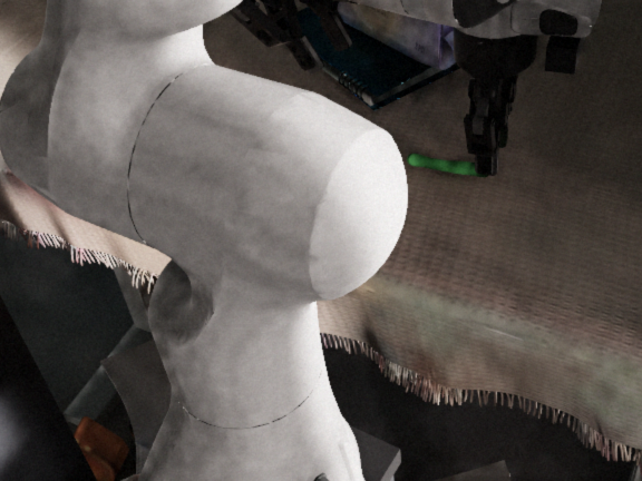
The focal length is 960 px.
(1) Determine the distance from the spot at (326, 276) to the green stick at (457, 168).
Solution: 56.1cm
(2) the spot at (326, 276) or the green stick at (457, 168) nearer to camera
Solution: the spot at (326, 276)
(3) Given the spot at (208, 380) and the spot at (211, 199), return the one closer to the camera.
Solution: the spot at (211, 199)
(4) Let me know the depth of the spot at (547, 109).
Solution: 107.7cm
(5) How far away does the spot at (342, 245) sit from the point where this was shot?
Solution: 46.9cm
